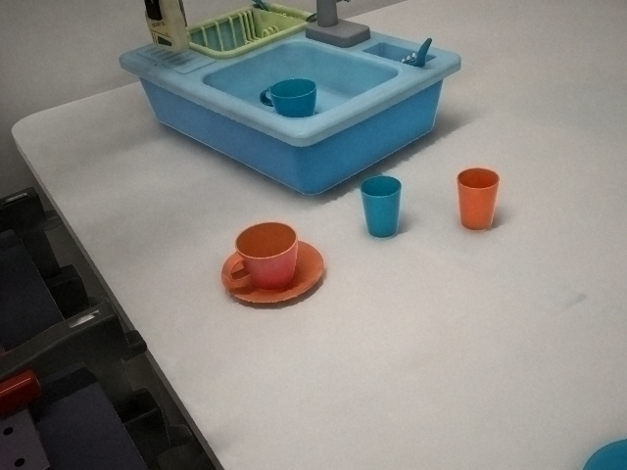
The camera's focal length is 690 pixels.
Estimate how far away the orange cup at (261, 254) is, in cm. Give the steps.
Actual size ≈ 6.3 cm
Endpoints: (254, 285), (270, 221)
Size in the image = √((270 − 254)² + (285 − 221)²) = 66 px
Distance from the camera = focal length × actual size / size in the image = 690 × 6.3 / 66 = 65.9 cm
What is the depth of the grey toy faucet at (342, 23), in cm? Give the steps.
Actual size ≈ 7.3 cm
Endpoints: (317, 17), (370, 31)
Size in the image = √((370 − 317)² + (31 − 17)²) = 55 px
Distance from the camera = focal length × actual size / size in the image = 690 × 7.3 / 55 = 91.6 cm
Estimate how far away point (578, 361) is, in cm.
54.0
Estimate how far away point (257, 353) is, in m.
0.582
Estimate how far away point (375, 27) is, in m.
1.220
